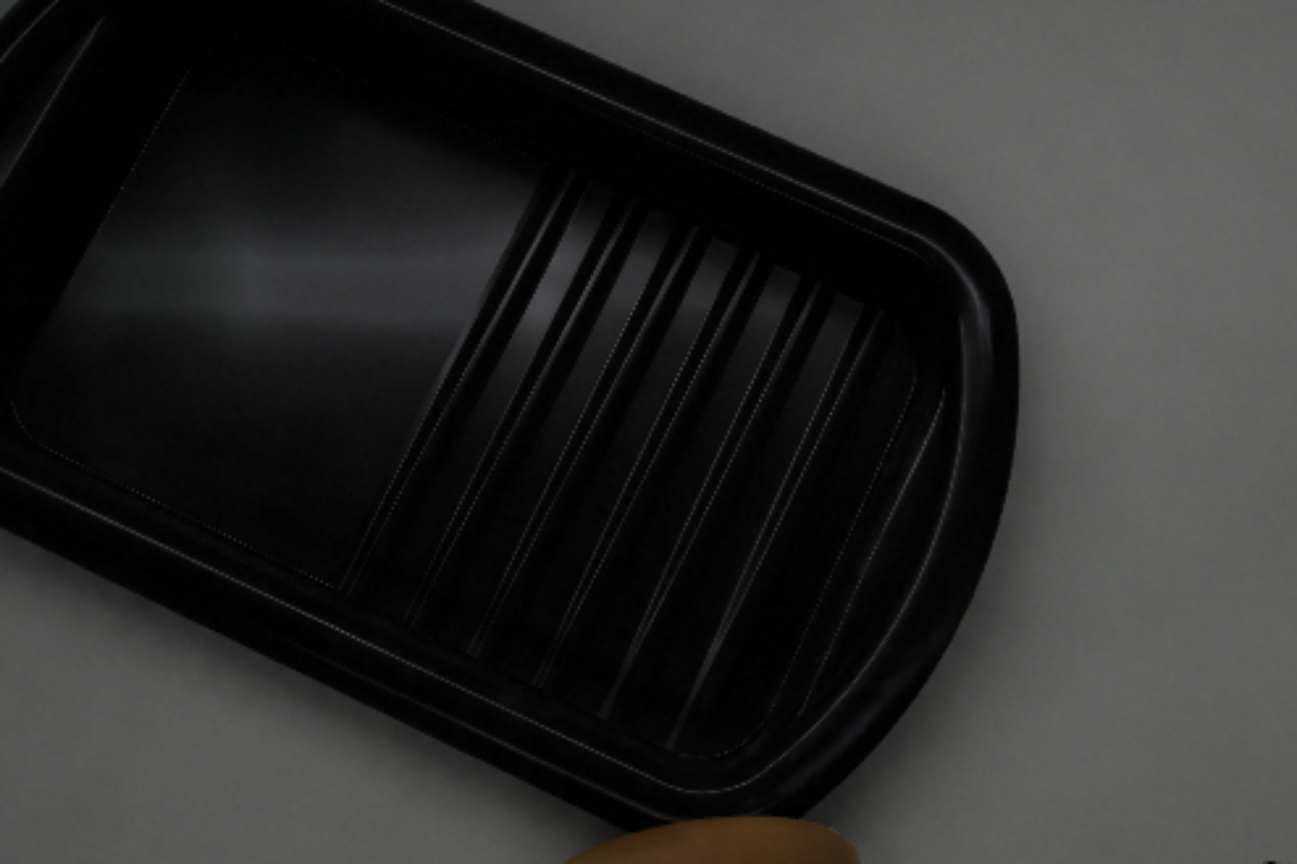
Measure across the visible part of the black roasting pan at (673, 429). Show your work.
Real span: about 15.1 cm
Edge pixels: (298, 671), (595, 55)
Span in the image = sqrt((595 - 298)^2 + (671 - 55)^2) = 684 px
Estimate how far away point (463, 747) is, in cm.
20.2
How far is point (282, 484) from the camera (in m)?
0.23
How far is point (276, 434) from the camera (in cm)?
23.6
